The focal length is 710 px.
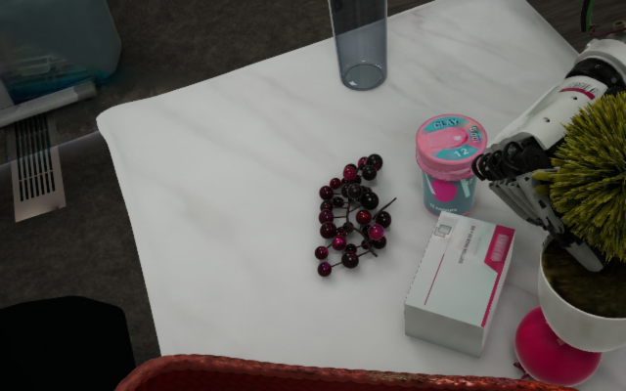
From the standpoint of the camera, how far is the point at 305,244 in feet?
2.723

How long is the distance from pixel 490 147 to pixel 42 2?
167.7 centimetres

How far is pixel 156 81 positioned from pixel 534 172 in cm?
182.9

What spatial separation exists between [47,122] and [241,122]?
135.1cm

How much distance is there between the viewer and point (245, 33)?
2304 millimetres

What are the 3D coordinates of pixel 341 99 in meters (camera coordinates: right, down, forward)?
(0.040, -0.133, 0.983)

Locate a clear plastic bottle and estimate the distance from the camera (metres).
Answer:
(365, 29), 0.902 metres

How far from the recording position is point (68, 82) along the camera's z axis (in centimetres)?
218.7

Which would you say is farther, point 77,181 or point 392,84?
point 77,181

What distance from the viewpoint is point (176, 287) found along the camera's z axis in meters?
0.811

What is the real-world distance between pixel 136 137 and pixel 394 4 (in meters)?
1.526

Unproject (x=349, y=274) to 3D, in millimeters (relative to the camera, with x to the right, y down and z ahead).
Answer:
(41, 88, 797)

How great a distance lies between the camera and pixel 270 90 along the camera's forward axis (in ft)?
3.319

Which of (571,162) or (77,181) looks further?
(77,181)

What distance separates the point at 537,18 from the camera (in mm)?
1074

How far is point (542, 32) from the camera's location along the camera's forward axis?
1034mm

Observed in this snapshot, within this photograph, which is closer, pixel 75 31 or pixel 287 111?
pixel 287 111

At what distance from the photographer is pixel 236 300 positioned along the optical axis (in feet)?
2.596
